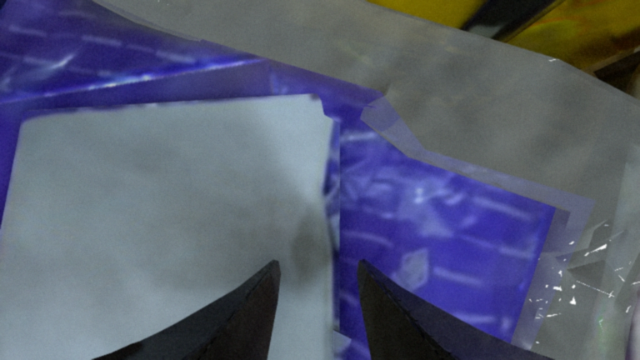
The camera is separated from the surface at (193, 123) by 5.5 in.
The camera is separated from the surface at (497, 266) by 5.1 in.
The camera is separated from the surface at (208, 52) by 6.1 in.
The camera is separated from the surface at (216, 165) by 5.4 in.
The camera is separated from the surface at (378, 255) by 5.5 in.
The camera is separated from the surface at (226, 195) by 5.3 in.
